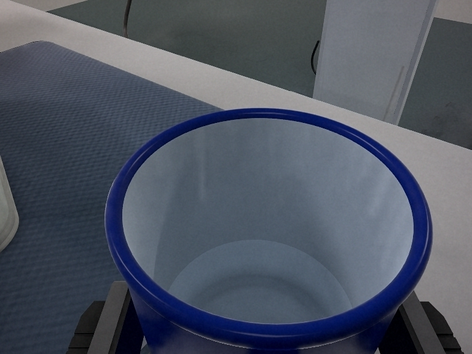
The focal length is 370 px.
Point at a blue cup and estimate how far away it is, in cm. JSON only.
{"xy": [274, 270], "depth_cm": 16.0}
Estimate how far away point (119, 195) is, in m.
0.084
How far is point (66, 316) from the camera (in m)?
0.194
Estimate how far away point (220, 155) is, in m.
0.119
